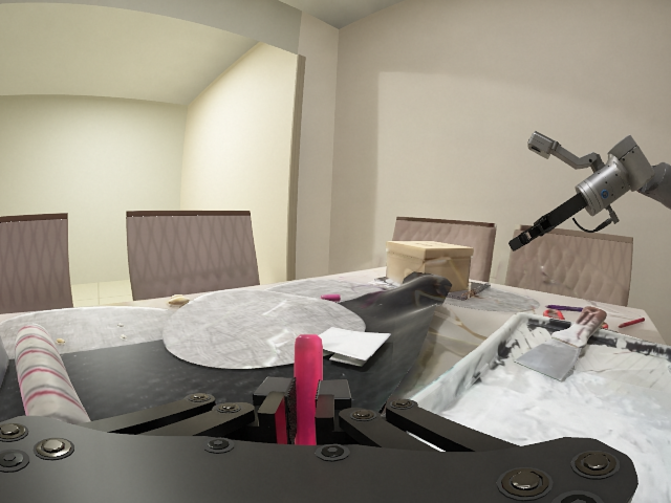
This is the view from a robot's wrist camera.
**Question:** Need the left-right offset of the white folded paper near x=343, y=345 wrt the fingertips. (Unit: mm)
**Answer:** Right by 19 mm.

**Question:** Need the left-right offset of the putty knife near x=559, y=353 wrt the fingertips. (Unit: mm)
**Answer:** Right by 273 mm.

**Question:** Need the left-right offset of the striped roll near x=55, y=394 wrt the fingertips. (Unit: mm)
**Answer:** Left by 199 mm.

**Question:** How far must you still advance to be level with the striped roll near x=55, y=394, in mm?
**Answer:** 55 mm.

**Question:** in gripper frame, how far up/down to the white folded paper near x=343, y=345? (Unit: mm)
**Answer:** Down by 42 mm.

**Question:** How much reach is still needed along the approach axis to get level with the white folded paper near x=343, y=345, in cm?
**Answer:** 30.4 cm.

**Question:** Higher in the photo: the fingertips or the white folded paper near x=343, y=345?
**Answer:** The white folded paper near x=343, y=345.

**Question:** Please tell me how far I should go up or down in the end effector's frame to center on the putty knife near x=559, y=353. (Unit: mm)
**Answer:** Down by 52 mm.

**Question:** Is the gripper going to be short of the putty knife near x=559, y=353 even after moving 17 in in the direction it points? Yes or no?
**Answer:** No.

